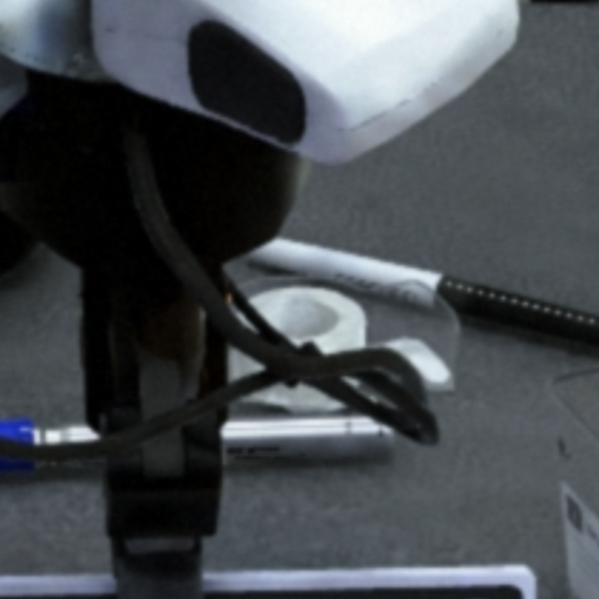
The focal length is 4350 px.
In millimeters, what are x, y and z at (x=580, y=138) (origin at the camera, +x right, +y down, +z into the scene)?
(103, -59, 1606)

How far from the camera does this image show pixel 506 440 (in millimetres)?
1414

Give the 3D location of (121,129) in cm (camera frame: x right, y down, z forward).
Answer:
(-4.0, -3.8, 98.9)

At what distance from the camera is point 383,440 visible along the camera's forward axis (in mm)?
1398

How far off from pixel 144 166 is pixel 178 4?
0.045 m

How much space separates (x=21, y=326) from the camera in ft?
4.845

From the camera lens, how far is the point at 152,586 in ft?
3.626

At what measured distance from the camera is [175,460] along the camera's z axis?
1.015m

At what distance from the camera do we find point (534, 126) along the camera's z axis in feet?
5.296

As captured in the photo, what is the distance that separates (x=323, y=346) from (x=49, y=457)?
477mm

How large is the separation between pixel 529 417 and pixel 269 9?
49.9 cm

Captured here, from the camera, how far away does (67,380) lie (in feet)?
4.741

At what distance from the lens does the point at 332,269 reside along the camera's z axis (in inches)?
59.04

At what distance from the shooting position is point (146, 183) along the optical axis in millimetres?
973

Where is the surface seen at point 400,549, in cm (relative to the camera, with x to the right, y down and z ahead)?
(3.2, 7.8, 135.5)
